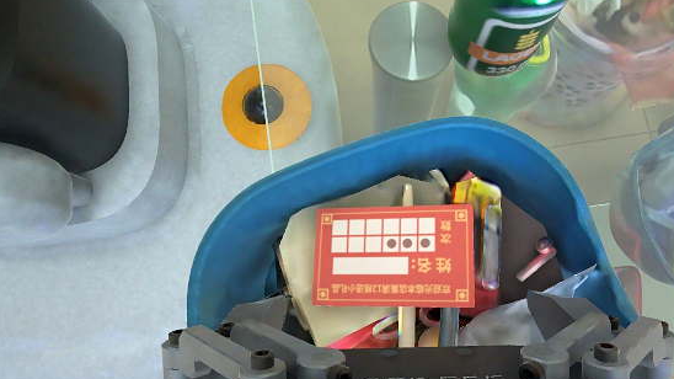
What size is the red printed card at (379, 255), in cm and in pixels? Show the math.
True span ≈ 8.8 cm
Opposite edges: (315, 255), (473, 255)
Apparent span = 473 - 315 = 158 px
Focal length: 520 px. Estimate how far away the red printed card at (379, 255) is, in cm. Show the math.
Depth = focal length · true span / apparent span = 520 · 8.8 / 158 = 29.0 cm
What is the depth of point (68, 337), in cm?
50.0
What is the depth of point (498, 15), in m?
0.295
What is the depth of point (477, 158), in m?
0.308
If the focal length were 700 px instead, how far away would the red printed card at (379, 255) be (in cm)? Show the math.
Depth = focal length · true span / apparent span = 700 · 8.8 / 158 = 39.0 cm
